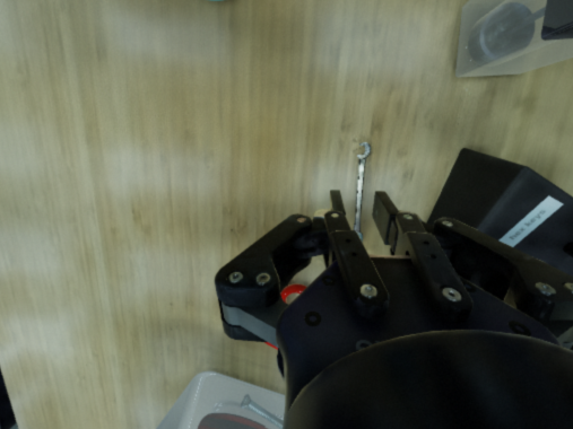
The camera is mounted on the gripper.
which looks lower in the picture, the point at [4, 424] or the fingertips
In the picture, the point at [4, 424] appears lower than the fingertips.
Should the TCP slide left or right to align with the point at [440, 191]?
Right, judging by the image.
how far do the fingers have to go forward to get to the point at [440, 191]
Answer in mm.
Estimated 23mm.
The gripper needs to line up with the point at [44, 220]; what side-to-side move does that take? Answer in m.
I'd say 0.294m left.
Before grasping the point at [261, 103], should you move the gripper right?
no
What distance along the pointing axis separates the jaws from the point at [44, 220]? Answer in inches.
The point at [44, 220] is 1.1in ahead.
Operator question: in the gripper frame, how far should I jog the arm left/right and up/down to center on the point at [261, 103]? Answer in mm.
It's 75mm left and 68mm up in the gripper's frame.
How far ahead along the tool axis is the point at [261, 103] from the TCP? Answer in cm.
Roughly 3.8cm ahead of the tips.
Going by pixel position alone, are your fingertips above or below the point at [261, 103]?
The fingertips appear below the point at [261, 103] in the picture.
